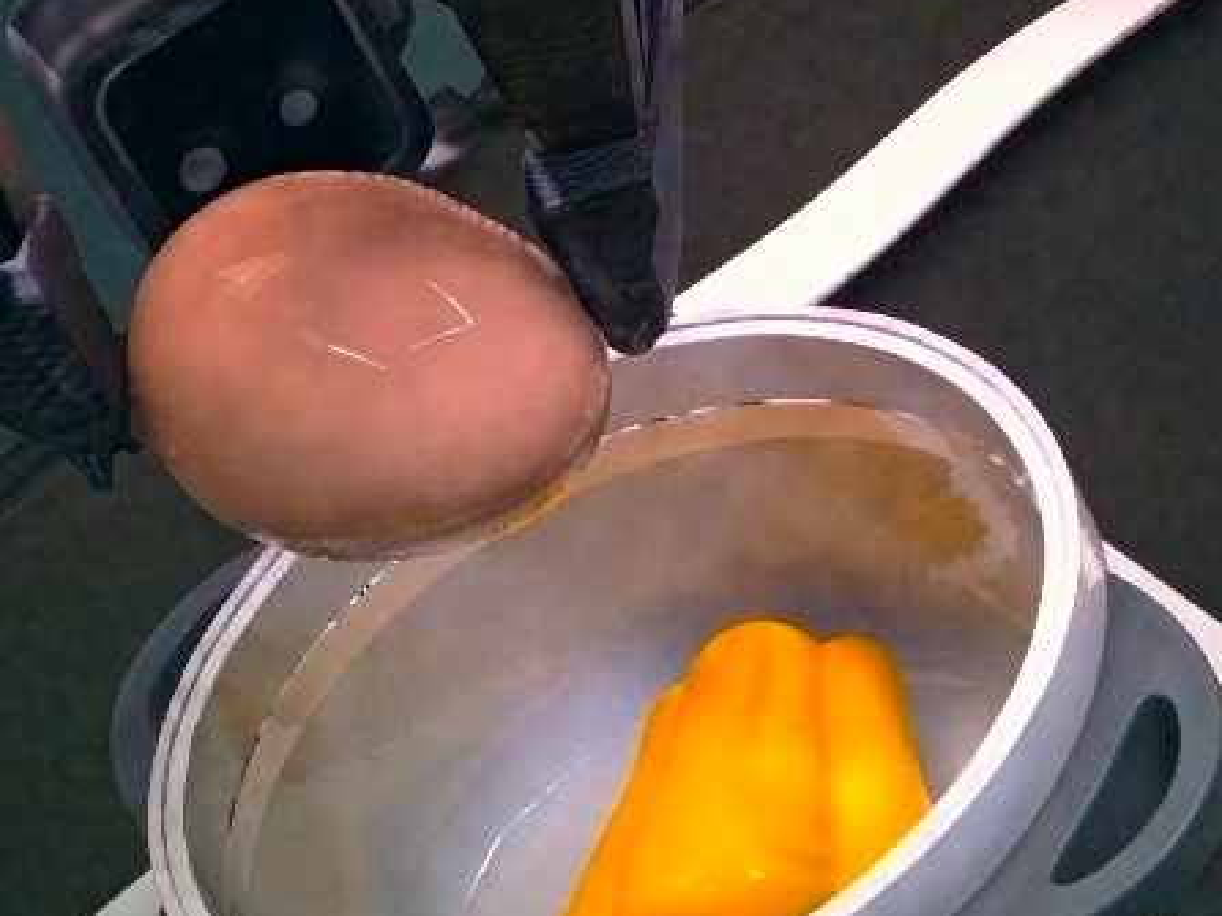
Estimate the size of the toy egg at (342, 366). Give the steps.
Actual size ≈ 5.1 cm
Edge pixels: (129, 366), (611, 366)
Size in pixels = 611 − 129 = 482 px
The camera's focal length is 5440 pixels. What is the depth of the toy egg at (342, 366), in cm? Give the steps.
Depth = focal length × actual size ÷ size in pixels = 5440 × 5.1 ÷ 482 = 57.6 cm
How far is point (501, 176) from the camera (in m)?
0.862
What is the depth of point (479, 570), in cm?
68.0
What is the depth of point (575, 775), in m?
0.695
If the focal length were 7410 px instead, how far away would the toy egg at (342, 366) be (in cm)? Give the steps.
Depth = focal length × actual size ÷ size in pixels = 7410 × 5.1 ÷ 482 = 78.4 cm
